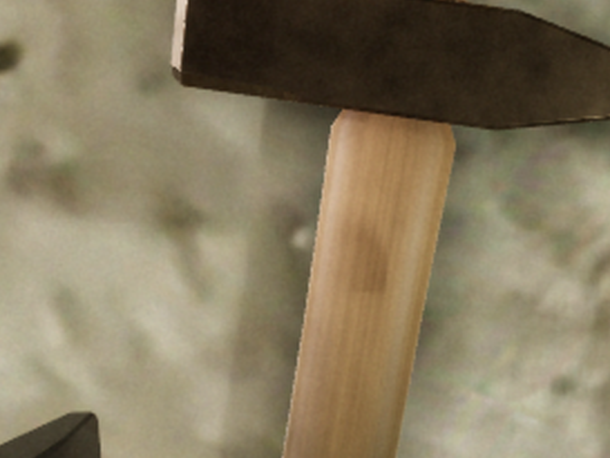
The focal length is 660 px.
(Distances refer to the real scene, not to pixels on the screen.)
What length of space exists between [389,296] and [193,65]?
0.06m

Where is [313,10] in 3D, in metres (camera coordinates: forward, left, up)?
(0.128, -0.002, 0.043)

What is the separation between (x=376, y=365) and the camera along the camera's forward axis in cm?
14.7

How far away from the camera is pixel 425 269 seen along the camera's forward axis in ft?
0.48

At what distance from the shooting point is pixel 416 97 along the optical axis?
13.1cm

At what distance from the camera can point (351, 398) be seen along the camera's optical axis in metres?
0.15

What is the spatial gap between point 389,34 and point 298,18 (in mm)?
18

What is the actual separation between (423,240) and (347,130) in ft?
0.09

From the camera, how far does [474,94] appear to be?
131mm

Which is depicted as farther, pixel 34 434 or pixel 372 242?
pixel 372 242

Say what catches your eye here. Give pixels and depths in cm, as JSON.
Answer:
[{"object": "hammer", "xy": [405, 59], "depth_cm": 13.0}]

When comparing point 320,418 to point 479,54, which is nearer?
point 479,54

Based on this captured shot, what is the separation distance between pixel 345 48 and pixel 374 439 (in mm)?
87

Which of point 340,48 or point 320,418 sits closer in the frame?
point 340,48

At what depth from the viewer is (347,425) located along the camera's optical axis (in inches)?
5.88

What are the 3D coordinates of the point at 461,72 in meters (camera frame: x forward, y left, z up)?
(0.130, -0.031, 0.031)

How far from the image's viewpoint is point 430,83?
13.0cm

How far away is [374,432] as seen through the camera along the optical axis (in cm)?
15.0
